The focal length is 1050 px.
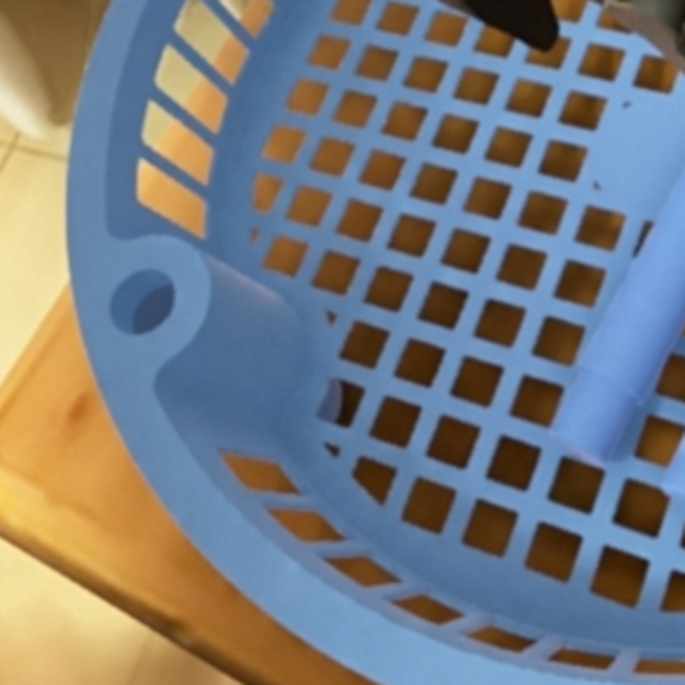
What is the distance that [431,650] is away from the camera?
239mm

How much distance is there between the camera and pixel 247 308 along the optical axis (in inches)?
11.97

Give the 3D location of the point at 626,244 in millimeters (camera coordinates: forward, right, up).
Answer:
(312, 87, 30)

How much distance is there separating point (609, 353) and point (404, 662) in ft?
0.322

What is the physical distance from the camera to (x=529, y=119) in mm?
337

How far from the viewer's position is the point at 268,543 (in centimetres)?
26.0

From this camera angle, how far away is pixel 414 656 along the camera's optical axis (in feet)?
0.787

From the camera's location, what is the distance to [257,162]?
367 mm

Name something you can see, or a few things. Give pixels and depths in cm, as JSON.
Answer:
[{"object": "blue tube", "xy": [611, 380], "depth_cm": 28.1}]

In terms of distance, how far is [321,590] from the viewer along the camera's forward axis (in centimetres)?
25.2

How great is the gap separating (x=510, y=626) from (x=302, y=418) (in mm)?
90

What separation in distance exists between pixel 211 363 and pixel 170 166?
0.078 meters

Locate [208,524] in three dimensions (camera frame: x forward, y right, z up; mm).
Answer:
(266, -31, -43)

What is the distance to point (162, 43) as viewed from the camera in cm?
33.7

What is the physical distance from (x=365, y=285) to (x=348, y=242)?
17mm
